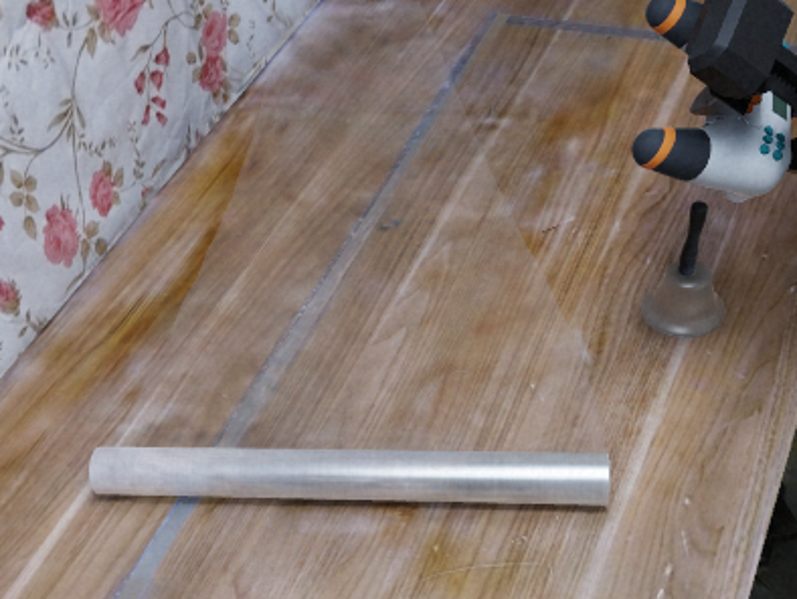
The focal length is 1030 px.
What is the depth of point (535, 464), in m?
0.845
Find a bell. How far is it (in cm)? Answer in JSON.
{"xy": [686, 304], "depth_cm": 94.9}
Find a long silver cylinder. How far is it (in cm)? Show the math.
Pixel: (365, 480)
Edge pixels: (89, 472), (610, 479)
Size in pixels = sqrt((610 - 89)^2 + (479 - 472)^2) = 521 px
Physical size: about 44.6 cm
Distance from the camera = focal length * physical size / size in pixels = 1030 * 44.6 / 521 = 88.2 cm
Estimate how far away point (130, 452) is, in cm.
91.7
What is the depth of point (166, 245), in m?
1.158
